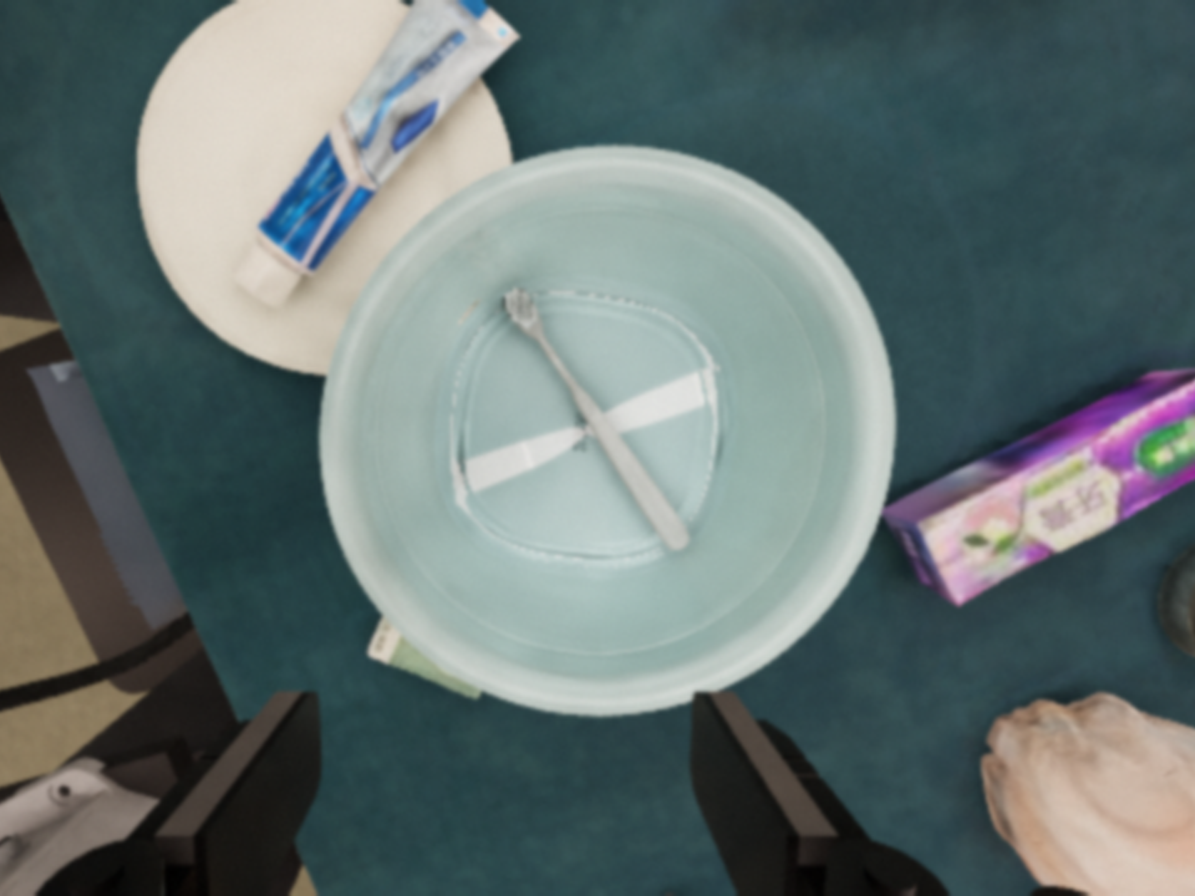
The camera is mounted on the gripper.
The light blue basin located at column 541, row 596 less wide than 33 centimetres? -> Yes.
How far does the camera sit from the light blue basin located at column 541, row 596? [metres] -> 0.313 metres from the camera.
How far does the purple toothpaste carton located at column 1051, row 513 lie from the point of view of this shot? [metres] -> Roughly 0.301 metres.
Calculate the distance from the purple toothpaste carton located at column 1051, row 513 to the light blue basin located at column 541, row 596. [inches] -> Approximately 11.5 inches.
